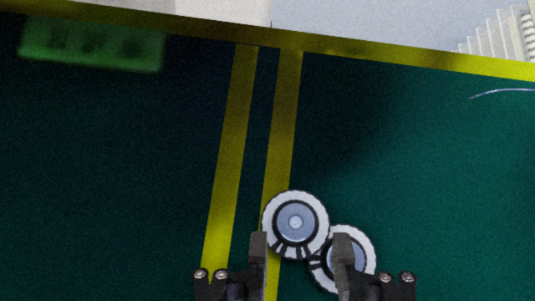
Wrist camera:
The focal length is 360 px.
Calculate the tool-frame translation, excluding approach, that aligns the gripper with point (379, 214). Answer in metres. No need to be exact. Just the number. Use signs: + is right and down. [0.05, 0.01]
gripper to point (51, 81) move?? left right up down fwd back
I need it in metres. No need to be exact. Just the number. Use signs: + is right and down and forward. [-0.16, -0.06, 0.08]
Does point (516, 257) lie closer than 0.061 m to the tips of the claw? no
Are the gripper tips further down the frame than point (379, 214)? yes
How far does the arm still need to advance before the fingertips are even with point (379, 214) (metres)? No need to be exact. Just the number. 0.05
